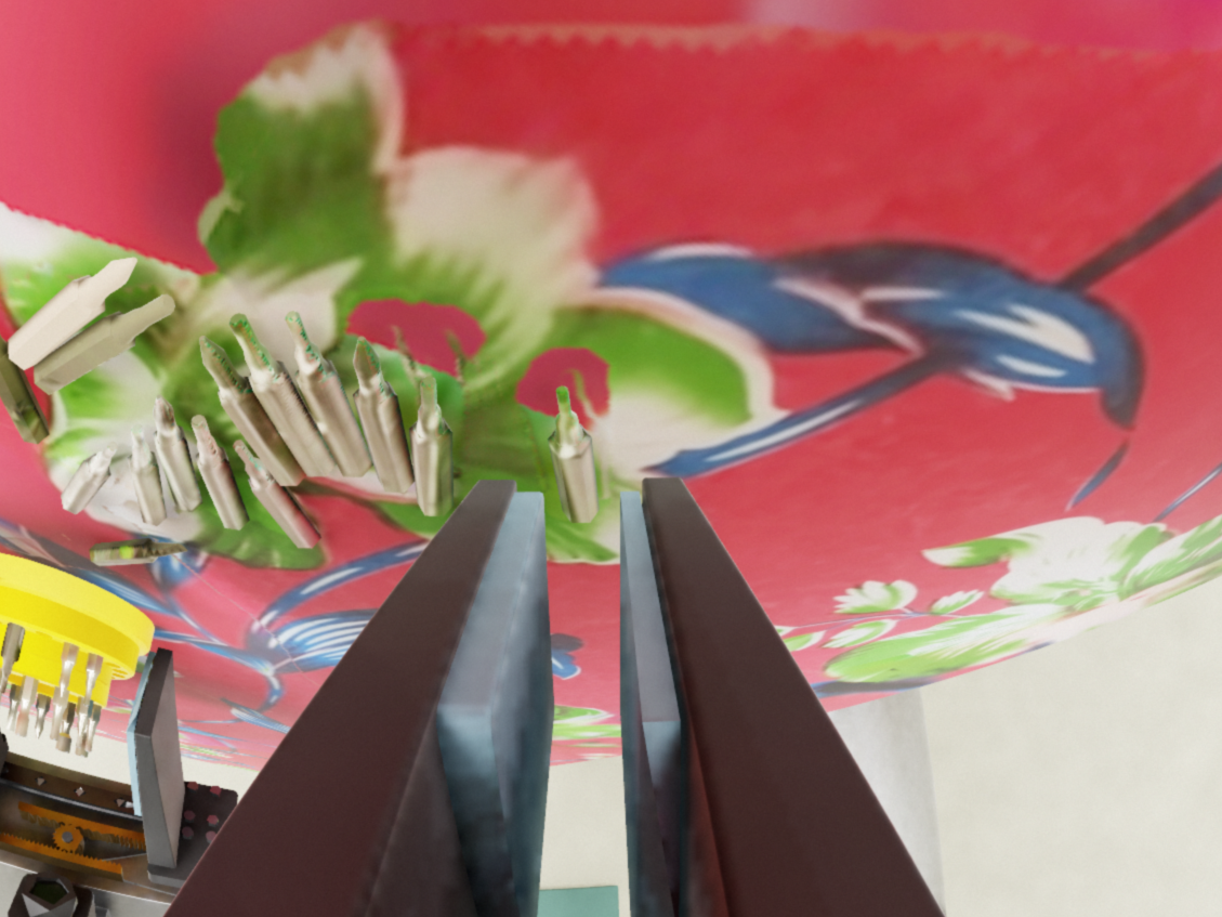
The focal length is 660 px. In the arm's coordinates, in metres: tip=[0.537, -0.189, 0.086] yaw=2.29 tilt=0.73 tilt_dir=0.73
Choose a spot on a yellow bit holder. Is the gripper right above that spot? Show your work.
Yellow bit holder: at (103, 644)
Where the gripper would land: (581, 509)
Offset right in the image ≈ -0.112 m
Offset up in the image ≈ -0.047 m
Image right, in the arm's axes = (cos(yaw), sin(yaw)) = (cos(2.29), sin(2.29)) = (-0.659, 0.752)
Image up, in the arm's axes = (-sin(yaw), cos(yaw)) = (-0.752, -0.659)
Move = offset right × image right + offset up × image up = -0.112 × (-0.659, 0.752) + (-0.047) × (-0.752, -0.659) = (0.109, -0.053) m
Target = tip + move = (0.537, -0.189) + (0.109, -0.053) = (0.646, -0.242) m
Length of the move = √(0.109² + (-0.053)²) = 0.121 m
Lined up (within 0.02 m)? 0.121 ≥ 0.02, so no
